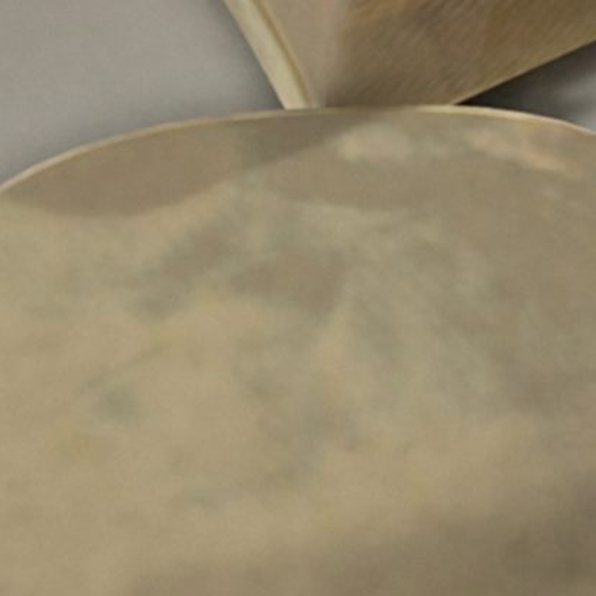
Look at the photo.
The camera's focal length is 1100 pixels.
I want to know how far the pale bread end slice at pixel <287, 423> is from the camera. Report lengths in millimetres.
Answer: ~127 mm
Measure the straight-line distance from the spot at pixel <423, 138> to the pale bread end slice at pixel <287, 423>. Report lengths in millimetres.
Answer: ~39 mm
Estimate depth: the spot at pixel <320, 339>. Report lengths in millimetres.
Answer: ~130 mm
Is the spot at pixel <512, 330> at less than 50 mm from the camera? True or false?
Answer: False
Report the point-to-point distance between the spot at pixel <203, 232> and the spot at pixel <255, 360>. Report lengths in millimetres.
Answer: ~17 mm
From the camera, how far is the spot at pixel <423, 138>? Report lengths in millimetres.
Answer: ~137 mm
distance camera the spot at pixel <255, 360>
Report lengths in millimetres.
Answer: ~130 mm
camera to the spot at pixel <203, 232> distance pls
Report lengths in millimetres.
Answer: ~135 mm
